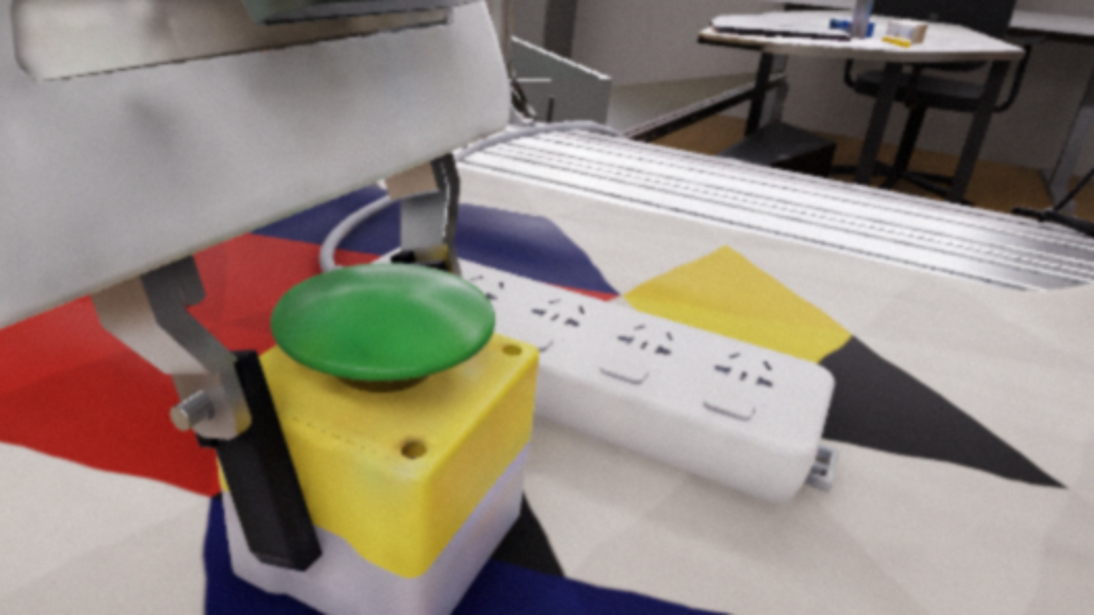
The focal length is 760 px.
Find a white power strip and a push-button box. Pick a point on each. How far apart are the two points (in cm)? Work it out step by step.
White power strip: pixel (674, 387), depth ≈ 29.7 cm
Push-button box: pixel (367, 437), depth ≈ 18.8 cm
Difference in the image plane ≈ 10.2 cm
Depth difference = 29.7 − 18.8 = 10.9 cm
Total distance = √(difference in the image plane² + depth difference²) = √(10.2² + 10.9²) = 14.9 cm
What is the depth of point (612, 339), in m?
0.328
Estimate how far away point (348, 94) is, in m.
0.204
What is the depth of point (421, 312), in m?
0.196
